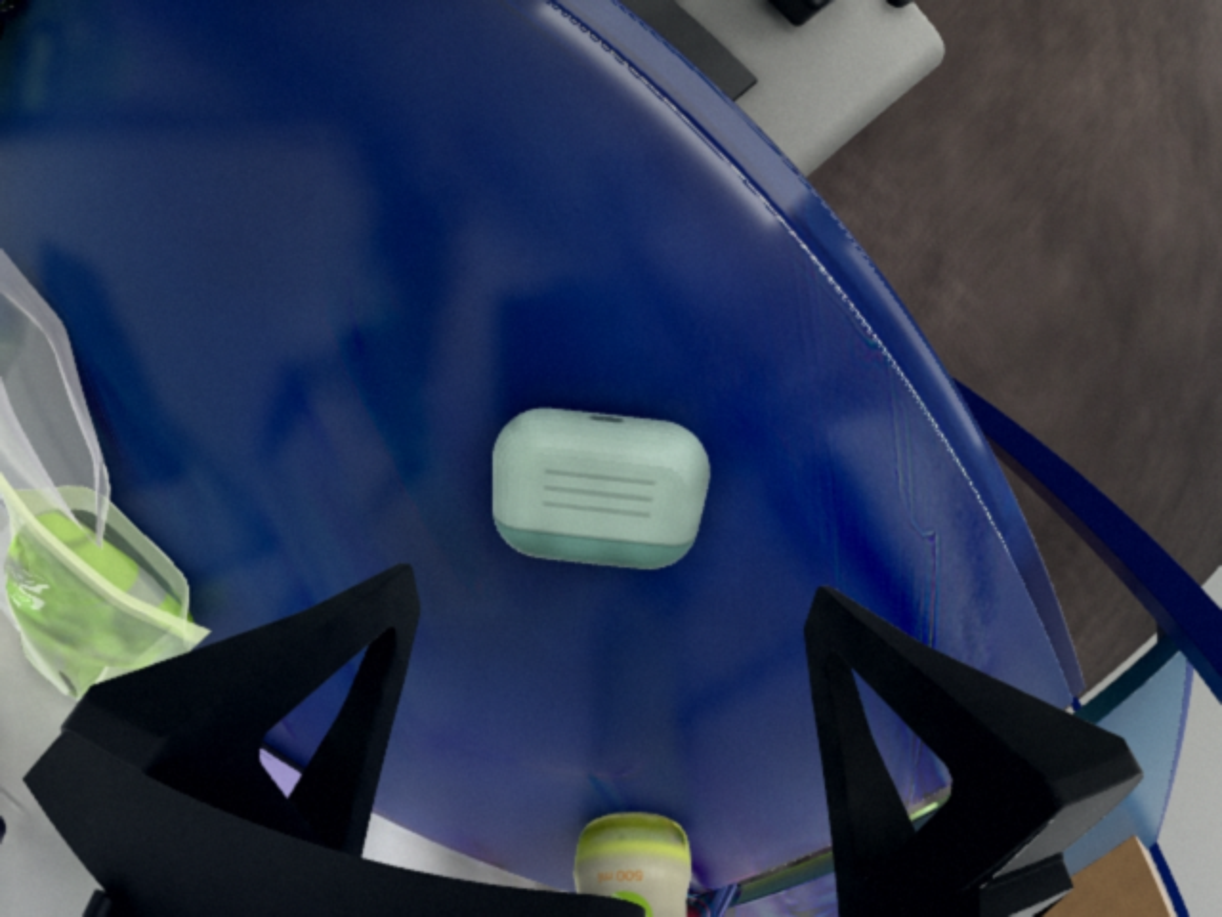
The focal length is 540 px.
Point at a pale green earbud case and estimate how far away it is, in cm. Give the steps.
Pixel: (590, 461)
Opposite edges: (492, 477), (704, 500)
Size in the image = √((704 − 492)² + (500 − 477)²) = 213 px
Physical size ≈ 5.8 cm
Distance from the camera = focal length × physical size / size in the image = 540 × 5.8 / 213 = 14.7 cm
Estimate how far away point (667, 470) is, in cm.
14.0
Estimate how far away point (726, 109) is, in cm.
11.5
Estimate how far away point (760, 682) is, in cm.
20.7
